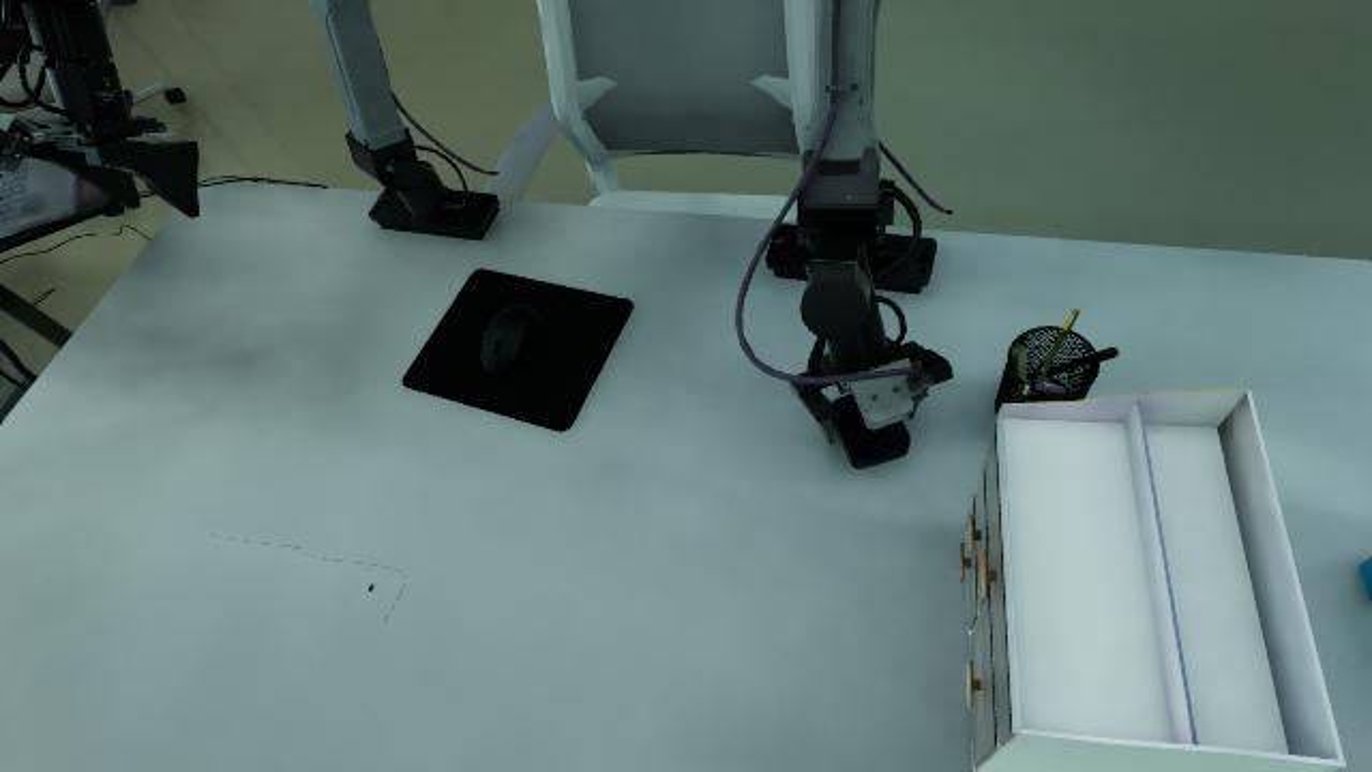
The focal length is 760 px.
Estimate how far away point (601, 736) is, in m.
0.72
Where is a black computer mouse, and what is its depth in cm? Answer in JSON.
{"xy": [511, 331], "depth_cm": 95.8}
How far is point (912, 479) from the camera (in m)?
0.79
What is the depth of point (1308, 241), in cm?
167.9
